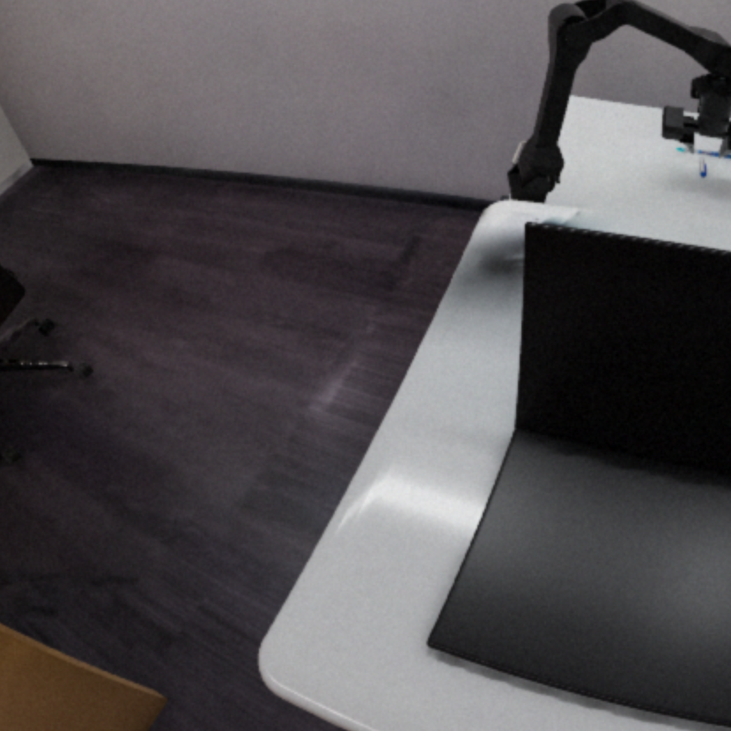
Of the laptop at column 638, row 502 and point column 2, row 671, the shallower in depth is the laptop at column 638, row 502.
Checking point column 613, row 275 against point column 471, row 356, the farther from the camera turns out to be point column 471, row 356.
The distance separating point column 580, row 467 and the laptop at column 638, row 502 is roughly 7.5 cm.
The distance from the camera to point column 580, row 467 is 60.5 cm.
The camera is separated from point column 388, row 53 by 172.8 cm.
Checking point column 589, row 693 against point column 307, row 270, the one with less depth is point column 589, row 693.
